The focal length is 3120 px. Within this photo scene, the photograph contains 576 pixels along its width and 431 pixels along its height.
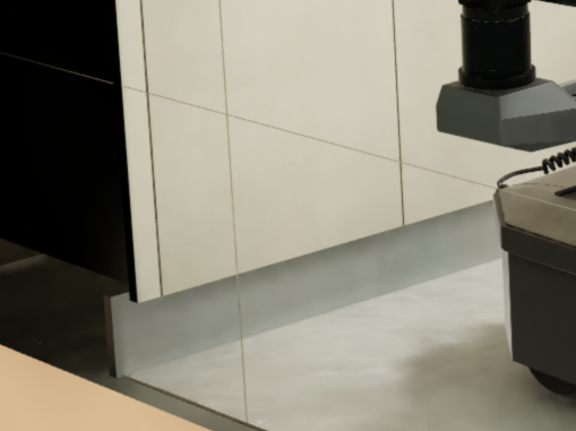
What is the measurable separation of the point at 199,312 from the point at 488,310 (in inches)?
15.85

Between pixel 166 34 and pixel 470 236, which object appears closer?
pixel 166 34

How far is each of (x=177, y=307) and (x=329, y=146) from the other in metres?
0.296

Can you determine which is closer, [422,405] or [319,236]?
[422,405]

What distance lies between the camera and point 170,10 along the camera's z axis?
12.923ft

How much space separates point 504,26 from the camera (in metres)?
3.549

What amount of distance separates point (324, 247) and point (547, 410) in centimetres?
46.4

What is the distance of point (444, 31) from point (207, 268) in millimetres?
483

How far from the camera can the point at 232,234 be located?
407.2 centimetres

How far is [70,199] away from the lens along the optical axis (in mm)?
4143

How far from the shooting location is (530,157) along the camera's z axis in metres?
4.381

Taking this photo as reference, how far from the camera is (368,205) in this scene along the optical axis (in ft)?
13.810

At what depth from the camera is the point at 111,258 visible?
409.6cm

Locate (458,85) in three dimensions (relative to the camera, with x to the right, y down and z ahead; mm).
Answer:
(197, -150, 3598)

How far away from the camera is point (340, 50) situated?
13.535 ft

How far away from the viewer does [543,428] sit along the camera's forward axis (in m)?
3.796

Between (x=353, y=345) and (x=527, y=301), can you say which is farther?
(x=353, y=345)

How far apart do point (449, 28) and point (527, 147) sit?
69.1 centimetres

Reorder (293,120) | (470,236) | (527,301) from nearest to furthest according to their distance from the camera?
(527,301) < (293,120) < (470,236)

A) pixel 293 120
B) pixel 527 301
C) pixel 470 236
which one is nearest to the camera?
pixel 527 301

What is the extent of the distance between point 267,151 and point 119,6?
1.048ft

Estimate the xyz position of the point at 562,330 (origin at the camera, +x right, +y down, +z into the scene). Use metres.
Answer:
(0.334, 0.140, 3.793)

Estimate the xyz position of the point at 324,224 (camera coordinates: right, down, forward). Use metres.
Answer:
(0.048, 0.012, 4.167)
